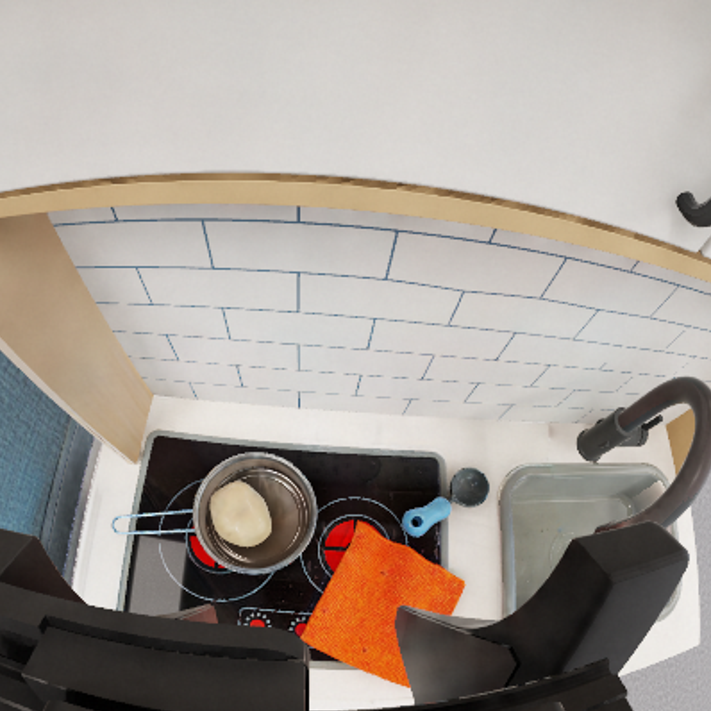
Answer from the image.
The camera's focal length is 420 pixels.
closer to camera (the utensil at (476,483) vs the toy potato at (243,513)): the toy potato
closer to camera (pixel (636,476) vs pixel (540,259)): pixel (540,259)
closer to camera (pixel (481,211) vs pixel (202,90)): pixel (202,90)
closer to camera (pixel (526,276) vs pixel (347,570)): pixel (526,276)
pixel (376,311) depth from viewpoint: 10.3 in
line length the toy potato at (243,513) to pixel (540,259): 10.4 in
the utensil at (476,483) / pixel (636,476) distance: 8.3 in
